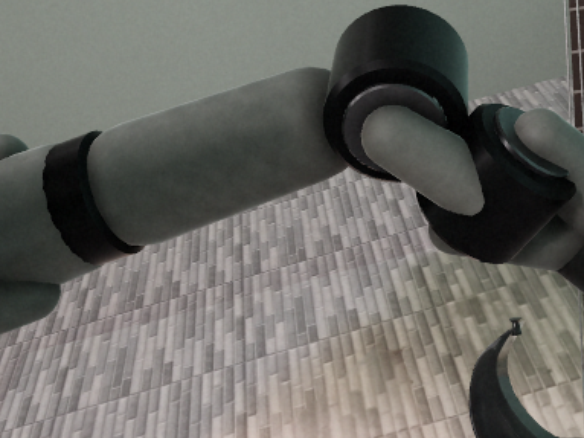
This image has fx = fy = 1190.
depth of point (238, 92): 54.9 centimeters
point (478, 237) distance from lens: 51.5 centimeters
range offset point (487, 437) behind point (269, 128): 63.5 centimeters
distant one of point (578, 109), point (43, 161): Point (578, 109)
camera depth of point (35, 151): 58.9 centimeters
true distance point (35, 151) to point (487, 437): 70.6 centimeters
